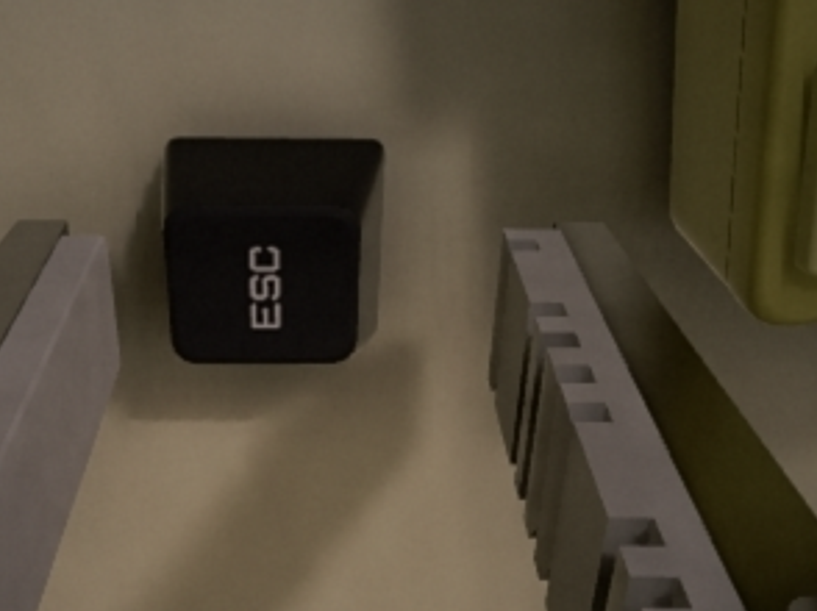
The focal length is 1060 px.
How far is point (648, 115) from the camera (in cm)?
8.7
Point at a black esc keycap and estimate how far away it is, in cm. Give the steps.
Pixel: (234, 243)
Edges: (273, 136), (273, 363)
Apparent span = 363 - 136 = 227 px
Real span: about 1.8 cm
Depth = focal length * real span / apparent span = 1060 * 1.8 / 227 = 8.4 cm
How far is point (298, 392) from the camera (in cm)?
10.1
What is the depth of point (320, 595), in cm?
11.5
